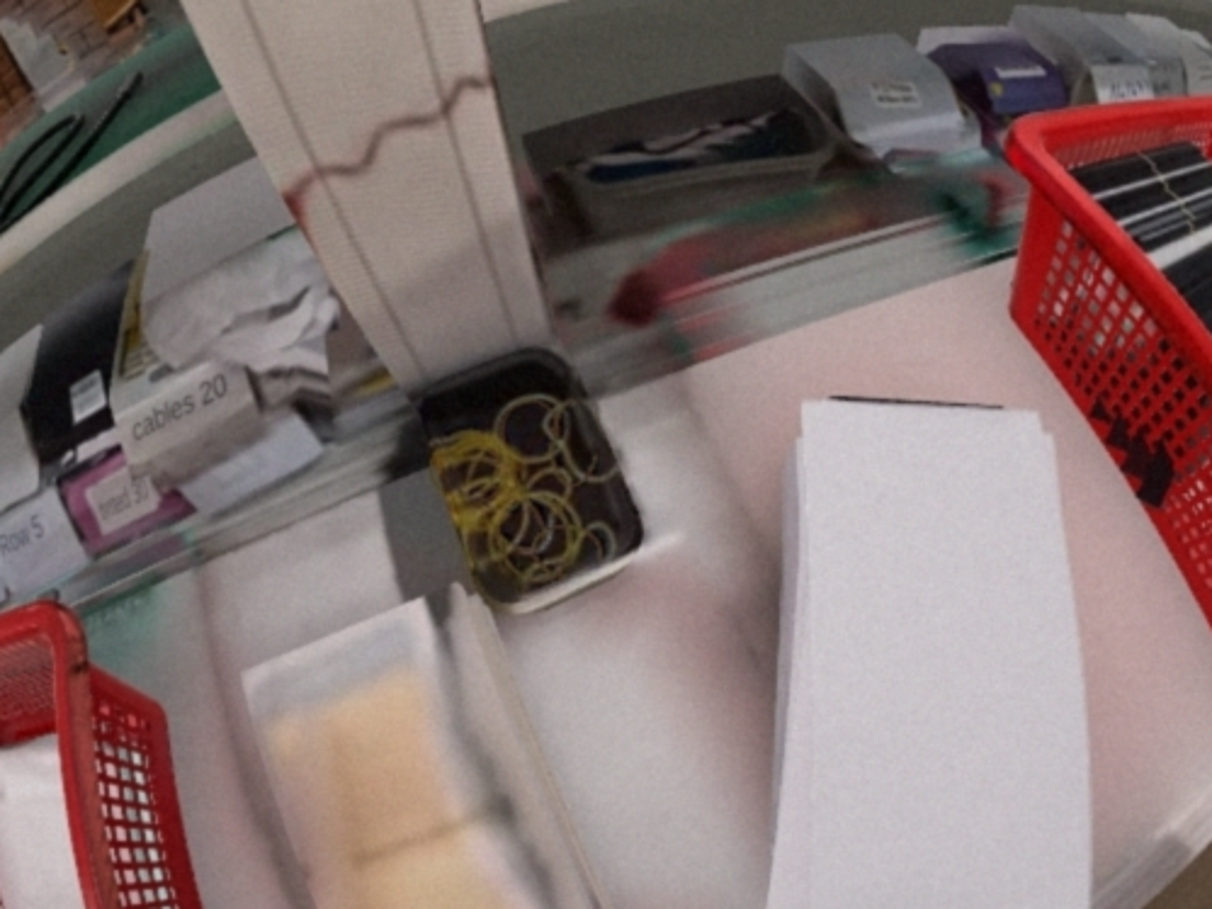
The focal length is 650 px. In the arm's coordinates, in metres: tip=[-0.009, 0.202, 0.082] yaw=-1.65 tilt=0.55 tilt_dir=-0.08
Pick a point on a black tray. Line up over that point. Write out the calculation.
Black tray: pixel (491, 382)
Spot straight below the gripper: (680, 842)
Gap right in the picture ~ -0.074 m
Gap up in the picture ~ 0.168 m
Picture right, in the arm's axes = (cos(yaw), sin(yaw)) = (cos(-1.65), sin(-1.65)) = (-0.079, -0.997)
Picture up, in the arm's axes = (-sin(yaw), cos(yaw)) = (0.997, -0.079)
Move = gap right * picture right + gap up * picture up = -0.074 * (-0.079, -0.997) + 0.168 * (0.997, -0.079) = (0.173, 0.061) m
New position = tip + move = (-0.009, 0.202) + (0.173, 0.061) = (0.164, 0.263) m
Length of the move = sqrt(0.173**2 + 0.061**2) = 0.183 m
Lined up to begin with (within 0.02 m)? 0.183 >= 0.02, so no
